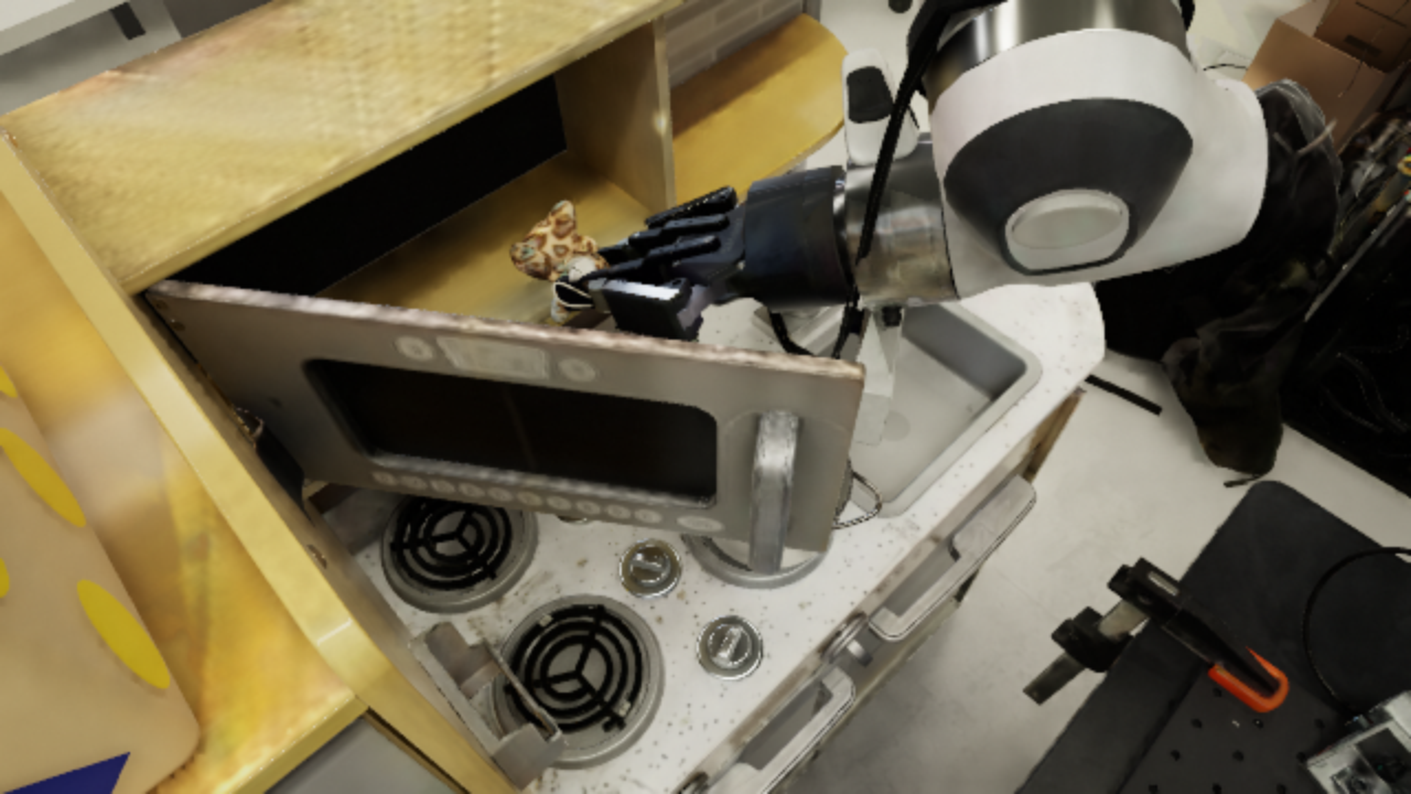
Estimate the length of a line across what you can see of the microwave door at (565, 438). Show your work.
Physical size ≈ 30.8 cm
Endpoints: (229, 399), (844, 472)
Apparent size = √((844 - 229)² + (472 - 399)²) = 619 px
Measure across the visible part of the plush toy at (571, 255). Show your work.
Physical size ≈ 4.1 cm
Endpoints: (538, 279), (594, 240)
Apparent size = √((594 - 538)² + (279 - 240)²) = 68 px
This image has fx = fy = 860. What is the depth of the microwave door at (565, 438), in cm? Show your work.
Depth = focal length · physical size / apparent size = 860 · 30.8 / 619 = 42.8 cm
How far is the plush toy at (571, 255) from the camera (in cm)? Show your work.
Depth = focal length · physical size / apparent size = 860 · 4.1 / 68 = 51.9 cm
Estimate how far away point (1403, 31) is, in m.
1.506
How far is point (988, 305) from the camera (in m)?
0.894
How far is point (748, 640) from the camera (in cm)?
68.1
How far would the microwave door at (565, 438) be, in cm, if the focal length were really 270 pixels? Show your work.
Depth = focal length · physical size / apparent size = 270 · 30.8 / 619 = 13.4 cm
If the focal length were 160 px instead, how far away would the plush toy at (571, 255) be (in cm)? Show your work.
Depth = focal length · physical size / apparent size = 160 · 4.1 / 68 = 9.6 cm
